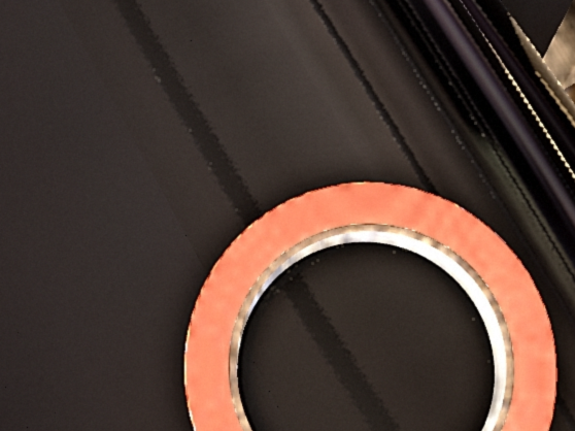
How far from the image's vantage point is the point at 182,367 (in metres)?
0.353

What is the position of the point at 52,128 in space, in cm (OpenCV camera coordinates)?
(-7.0, -2.6, 36.5)

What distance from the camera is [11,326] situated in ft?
1.176

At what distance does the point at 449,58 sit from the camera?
37.1 cm

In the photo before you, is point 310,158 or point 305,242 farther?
point 310,158

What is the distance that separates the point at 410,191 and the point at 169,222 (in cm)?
7.2

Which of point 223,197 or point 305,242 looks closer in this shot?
point 305,242

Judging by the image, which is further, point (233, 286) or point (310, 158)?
point (310, 158)

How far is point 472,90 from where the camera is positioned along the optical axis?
0.369m

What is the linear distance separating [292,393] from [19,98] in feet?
0.389

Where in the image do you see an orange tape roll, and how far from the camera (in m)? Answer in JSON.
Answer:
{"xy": [415, 218], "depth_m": 0.338}

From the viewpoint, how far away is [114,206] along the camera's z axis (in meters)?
0.361

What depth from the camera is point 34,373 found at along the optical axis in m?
0.356

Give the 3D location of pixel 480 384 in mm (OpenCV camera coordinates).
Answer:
(54, 47, 347)

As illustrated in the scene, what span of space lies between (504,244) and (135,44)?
0.124 m

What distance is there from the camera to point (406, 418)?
1.139ft

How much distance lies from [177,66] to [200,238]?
5.2cm

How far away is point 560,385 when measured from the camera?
0.347 metres
